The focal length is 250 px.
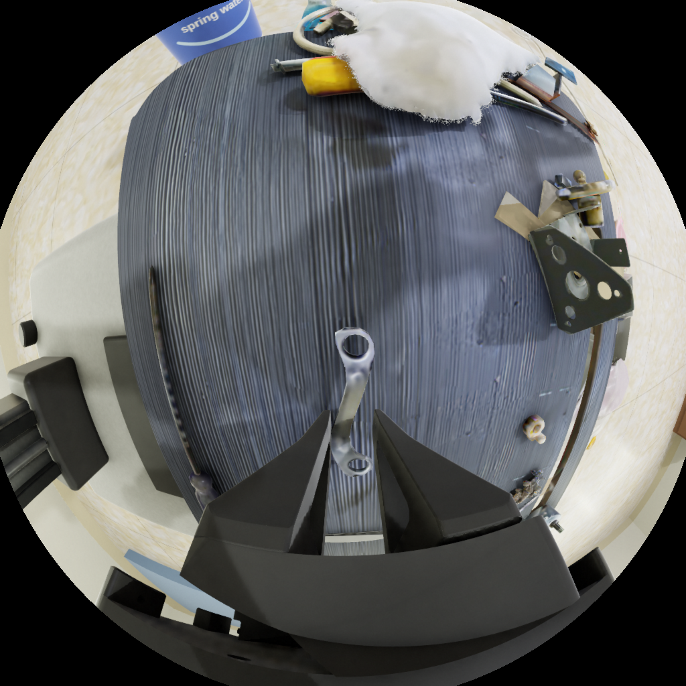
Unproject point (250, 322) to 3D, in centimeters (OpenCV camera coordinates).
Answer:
(-4.7, -1.0, 12.1)

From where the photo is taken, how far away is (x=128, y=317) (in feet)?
0.39

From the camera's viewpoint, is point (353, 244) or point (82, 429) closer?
point (353, 244)

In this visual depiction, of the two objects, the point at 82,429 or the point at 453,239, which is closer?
the point at 453,239

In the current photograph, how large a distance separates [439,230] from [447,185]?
0.03 metres

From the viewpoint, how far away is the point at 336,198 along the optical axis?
107 mm

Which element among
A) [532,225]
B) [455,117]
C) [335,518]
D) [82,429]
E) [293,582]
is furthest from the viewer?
[82,429]

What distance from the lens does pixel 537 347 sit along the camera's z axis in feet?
0.41

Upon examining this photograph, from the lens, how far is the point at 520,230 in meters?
0.11

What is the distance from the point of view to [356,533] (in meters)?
0.16

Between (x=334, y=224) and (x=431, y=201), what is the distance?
0.05 metres

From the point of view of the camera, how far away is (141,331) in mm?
122

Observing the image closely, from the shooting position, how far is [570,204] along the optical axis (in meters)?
0.10

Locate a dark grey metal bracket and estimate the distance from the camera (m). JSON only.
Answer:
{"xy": [583, 290], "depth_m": 0.109}

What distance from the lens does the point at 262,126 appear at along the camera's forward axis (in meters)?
0.10

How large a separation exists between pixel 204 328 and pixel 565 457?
0.32 m

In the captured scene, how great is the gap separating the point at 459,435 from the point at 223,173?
0.677ft

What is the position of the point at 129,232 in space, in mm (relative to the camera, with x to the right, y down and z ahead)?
(-137, -71, 107)
